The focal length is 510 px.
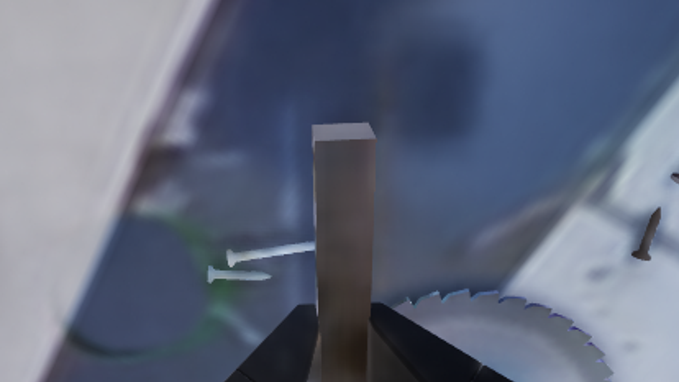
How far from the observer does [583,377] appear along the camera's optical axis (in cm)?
18.5

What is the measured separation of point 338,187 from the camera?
8.5 cm

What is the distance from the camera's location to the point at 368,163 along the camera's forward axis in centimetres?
8.4

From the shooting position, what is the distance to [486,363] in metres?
0.178

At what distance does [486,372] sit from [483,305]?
102mm

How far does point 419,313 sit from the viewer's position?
0.552 feet

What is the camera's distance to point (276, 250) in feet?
0.504

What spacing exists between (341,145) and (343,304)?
31mm

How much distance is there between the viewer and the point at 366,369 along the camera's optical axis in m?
0.101

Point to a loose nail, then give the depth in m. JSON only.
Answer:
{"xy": [243, 256], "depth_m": 0.152}

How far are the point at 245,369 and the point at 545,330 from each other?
0.132 meters

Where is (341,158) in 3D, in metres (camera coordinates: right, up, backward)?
(0.000, 0.005, -0.083)

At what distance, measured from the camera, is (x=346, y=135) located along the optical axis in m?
0.084

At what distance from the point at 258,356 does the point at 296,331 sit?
0.012 meters

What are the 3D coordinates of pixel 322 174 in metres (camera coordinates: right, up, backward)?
(-0.003, 0.003, -0.084)
